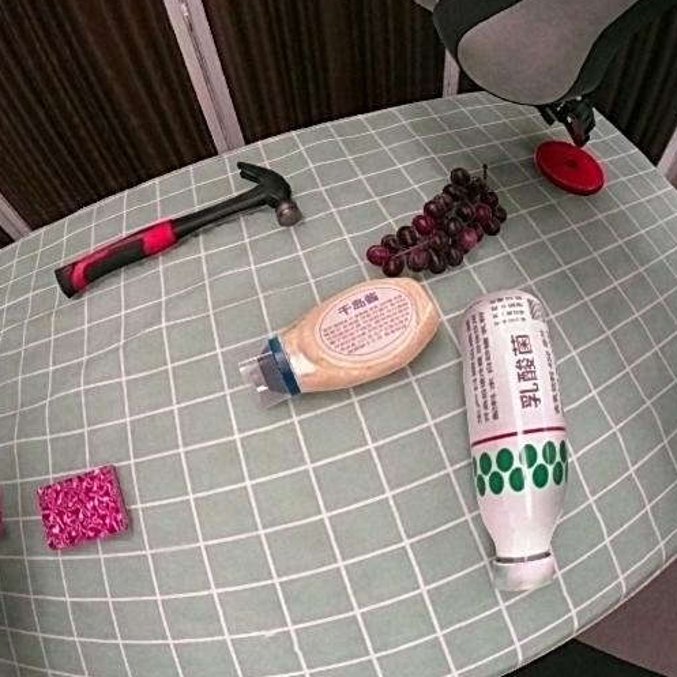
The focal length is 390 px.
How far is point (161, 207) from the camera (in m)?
0.45
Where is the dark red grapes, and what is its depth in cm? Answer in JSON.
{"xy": [440, 219], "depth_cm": 35.1}
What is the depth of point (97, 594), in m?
0.21
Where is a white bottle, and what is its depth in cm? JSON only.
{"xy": [537, 440], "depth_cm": 18.8}
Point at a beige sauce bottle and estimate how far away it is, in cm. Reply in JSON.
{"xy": [390, 327], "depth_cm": 27.0}
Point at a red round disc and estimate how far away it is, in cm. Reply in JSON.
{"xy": [582, 166], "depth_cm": 37.4}
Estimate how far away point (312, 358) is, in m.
0.27
